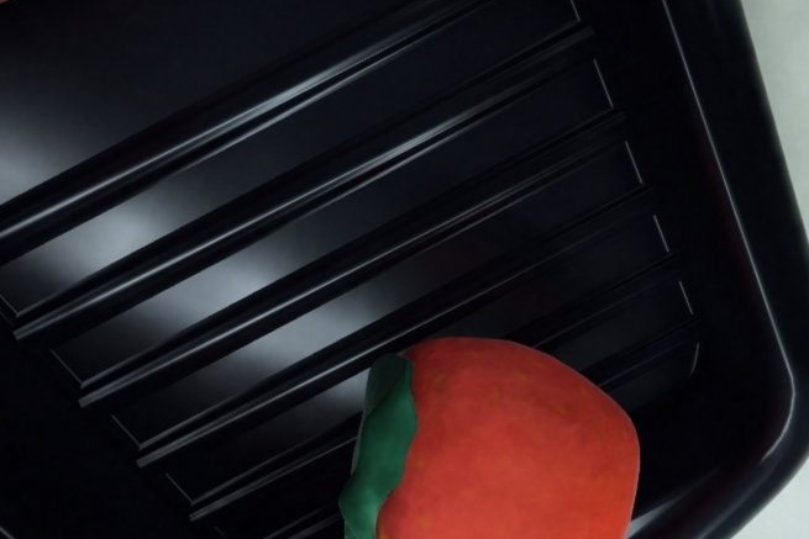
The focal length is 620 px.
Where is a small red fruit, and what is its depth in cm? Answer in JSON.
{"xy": [455, 496], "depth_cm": 9.2}
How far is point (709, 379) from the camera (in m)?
0.144
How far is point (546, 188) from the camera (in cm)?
12.7
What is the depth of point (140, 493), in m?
0.127
